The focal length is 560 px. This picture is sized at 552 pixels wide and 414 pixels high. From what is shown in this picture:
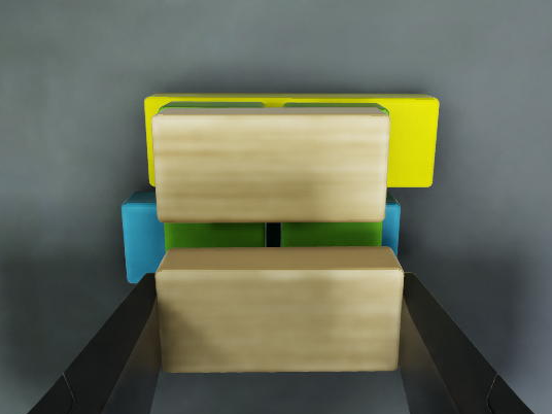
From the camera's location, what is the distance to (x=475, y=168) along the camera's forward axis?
0.182 meters

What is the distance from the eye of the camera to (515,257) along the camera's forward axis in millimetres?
191

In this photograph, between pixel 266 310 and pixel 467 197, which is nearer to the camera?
pixel 266 310

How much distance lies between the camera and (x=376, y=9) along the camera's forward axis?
169 millimetres

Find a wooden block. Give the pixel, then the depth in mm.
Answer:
(331,323), 128 mm

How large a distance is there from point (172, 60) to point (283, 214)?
0.068 meters

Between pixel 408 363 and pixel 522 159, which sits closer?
pixel 408 363

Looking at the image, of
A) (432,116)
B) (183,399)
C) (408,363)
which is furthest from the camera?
(183,399)

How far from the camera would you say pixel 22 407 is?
0.680 feet

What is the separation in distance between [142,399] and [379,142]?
0.078 meters

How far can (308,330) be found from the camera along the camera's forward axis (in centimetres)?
12.8

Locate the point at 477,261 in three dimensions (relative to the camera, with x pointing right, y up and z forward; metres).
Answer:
(0.068, -0.018, 0.191)

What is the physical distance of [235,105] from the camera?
149mm

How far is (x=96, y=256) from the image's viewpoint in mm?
191

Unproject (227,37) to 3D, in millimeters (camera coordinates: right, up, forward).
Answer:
(-15, 51, 171)

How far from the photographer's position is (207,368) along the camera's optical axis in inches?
5.17

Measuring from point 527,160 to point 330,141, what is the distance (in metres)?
0.085

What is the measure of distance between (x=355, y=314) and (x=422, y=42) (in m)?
0.090
